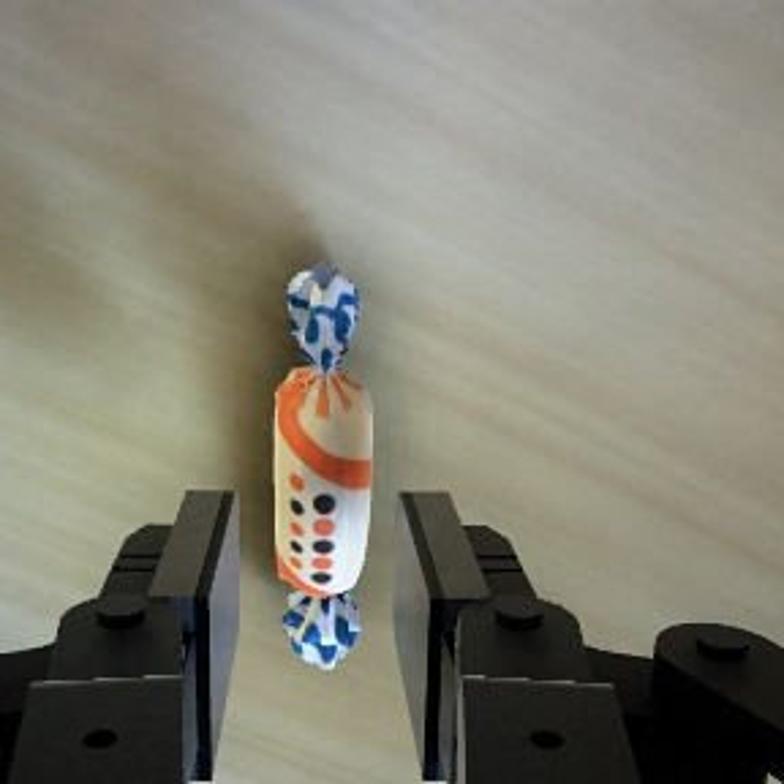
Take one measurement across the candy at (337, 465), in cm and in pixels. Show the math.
Actual span ≈ 1.4 cm
Edges: (275, 465), (372, 465)
Span in pixels = 372 − 275 = 97 px
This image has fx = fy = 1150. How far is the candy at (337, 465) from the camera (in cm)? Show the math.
Depth = focal length × actual span / span in pixels = 1150 × 1.4 / 97 = 16.6 cm
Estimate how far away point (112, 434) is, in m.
0.178
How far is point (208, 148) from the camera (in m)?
0.151
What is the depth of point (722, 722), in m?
0.101
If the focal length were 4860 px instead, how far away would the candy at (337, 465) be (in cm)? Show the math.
Depth = focal length × actual span / span in pixels = 4860 × 1.4 / 97 = 70.1 cm
